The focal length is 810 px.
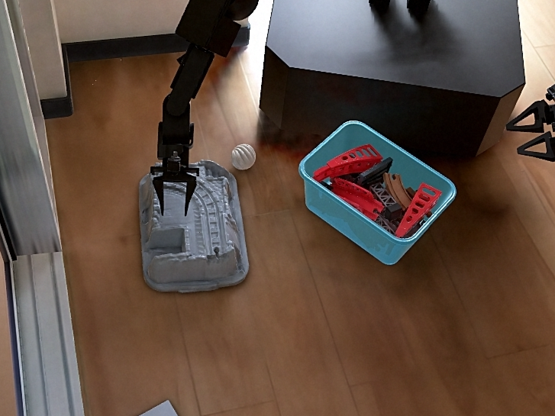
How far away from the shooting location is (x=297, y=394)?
1.627 meters

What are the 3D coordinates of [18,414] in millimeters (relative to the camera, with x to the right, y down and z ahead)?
(-483, 386, 1507)

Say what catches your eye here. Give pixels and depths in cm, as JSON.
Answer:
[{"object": "white door track", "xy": [45, 377], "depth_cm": 160.0}, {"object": "curved wooden track", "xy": [401, 198], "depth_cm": 183.7}, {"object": "long red bridge ramp", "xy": [321, 172], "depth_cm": 181.5}]

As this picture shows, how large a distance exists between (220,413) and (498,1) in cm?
121.4

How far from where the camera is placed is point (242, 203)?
189.5cm

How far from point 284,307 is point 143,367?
0.323 metres

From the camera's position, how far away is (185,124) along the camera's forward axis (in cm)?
170.1

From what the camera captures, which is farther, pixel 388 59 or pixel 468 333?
pixel 388 59

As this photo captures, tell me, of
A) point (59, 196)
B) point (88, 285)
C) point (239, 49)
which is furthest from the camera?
point (239, 49)

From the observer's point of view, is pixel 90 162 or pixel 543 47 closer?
pixel 90 162

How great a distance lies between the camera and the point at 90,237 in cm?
180.4

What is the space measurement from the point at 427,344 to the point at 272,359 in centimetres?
33.2

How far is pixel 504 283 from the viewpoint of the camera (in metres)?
1.827

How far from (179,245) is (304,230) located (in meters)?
0.293

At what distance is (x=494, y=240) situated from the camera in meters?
1.895

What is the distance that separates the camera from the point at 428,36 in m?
1.923

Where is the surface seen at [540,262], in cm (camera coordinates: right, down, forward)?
(60.7, 12.5, 187.0)

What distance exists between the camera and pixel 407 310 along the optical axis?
1.764m
